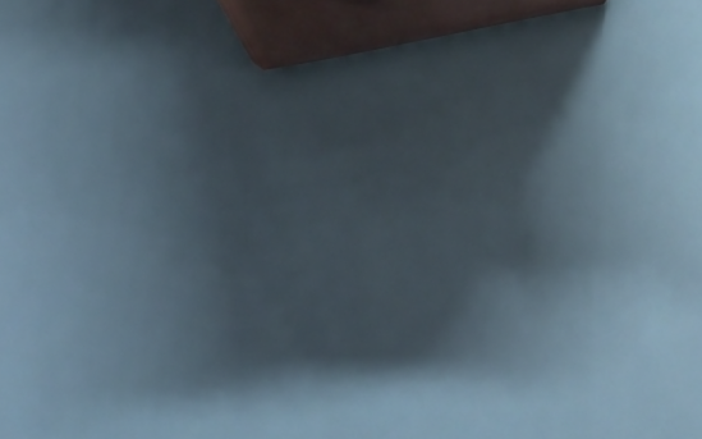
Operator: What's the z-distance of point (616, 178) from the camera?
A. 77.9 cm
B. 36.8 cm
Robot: B.
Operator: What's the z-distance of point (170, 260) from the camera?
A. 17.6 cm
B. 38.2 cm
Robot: B.
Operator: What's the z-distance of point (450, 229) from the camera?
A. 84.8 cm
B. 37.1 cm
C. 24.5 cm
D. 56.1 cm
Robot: B.
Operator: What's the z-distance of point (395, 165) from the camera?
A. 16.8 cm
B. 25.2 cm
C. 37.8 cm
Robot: C.
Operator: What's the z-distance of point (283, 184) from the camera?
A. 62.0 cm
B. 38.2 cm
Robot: B.
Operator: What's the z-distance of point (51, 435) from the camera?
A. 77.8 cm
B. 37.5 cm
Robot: B.
